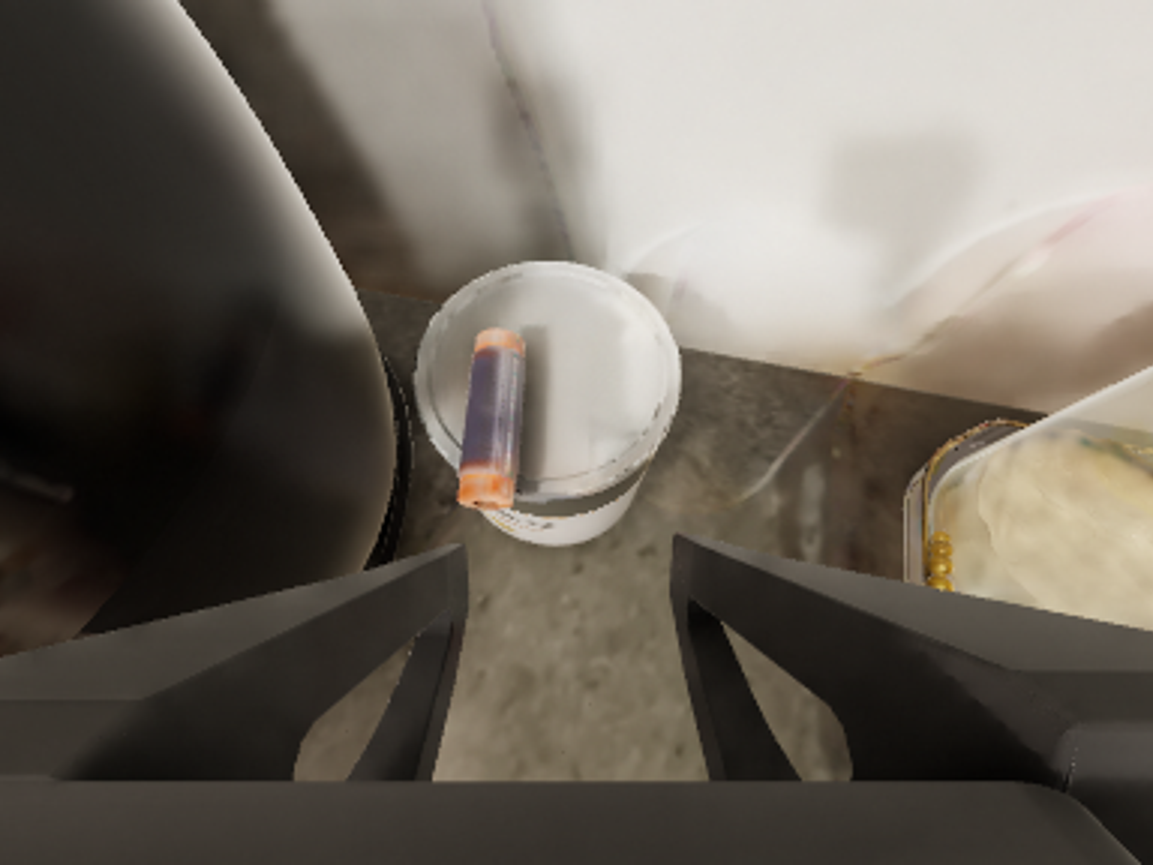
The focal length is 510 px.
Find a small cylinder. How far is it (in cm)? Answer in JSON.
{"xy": [478, 452], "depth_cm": 15.0}
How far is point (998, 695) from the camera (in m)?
0.03
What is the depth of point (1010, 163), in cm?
17.9
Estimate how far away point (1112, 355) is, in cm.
25.1
